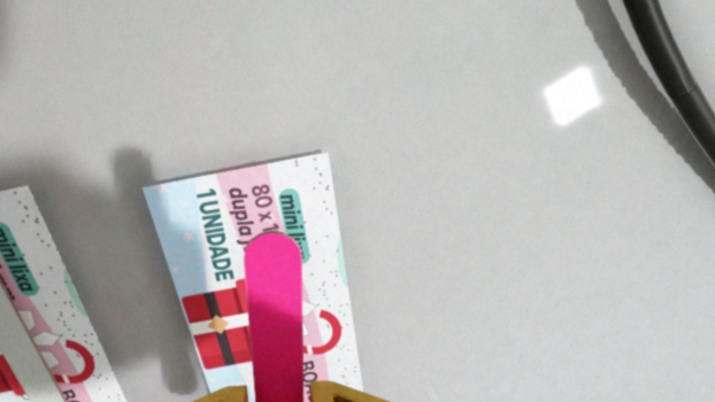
Operator: If the end effector travels 7 cm straight along where it's pointed, does it stop short of the card at (84, 361)? Answer yes or no.
Robot: no
Operator: Is the card at (84, 361) further left than the gripper is? Answer yes or no.
Robot: yes
Operator: How far must the jaws travel forward to reach the level of the black glue gun cord at (639, 0)? Tell me briefly.
Robot: 4.0 cm along the approach axis.
Operator: Is the black glue gun cord at (639, 0) on the gripper's line, within 4.4 cm? Answer yes or no.
Robot: no
